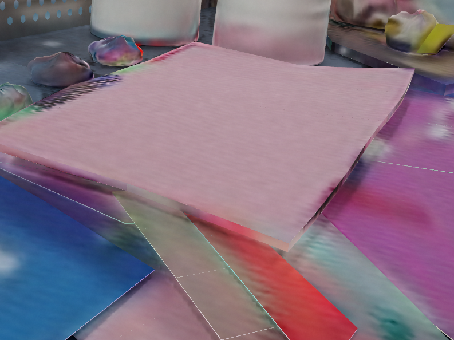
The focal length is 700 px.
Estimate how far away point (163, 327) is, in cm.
16.8
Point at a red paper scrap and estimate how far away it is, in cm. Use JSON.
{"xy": [291, 310], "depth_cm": 17.2}
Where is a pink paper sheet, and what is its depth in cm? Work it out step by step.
Position in the image: (267, 172)
Edges: (6, 117), (358, 161)
Apparent size = √((358 - 6)² + (161 - 117)²) = 355 px
Physical size ≈ 12.6 cm
Distance from the camera = focal length × physical size / apparent size = 700 × 12.6 / 355 = 24.8 cm
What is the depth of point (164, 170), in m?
0.223
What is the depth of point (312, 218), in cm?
20.0
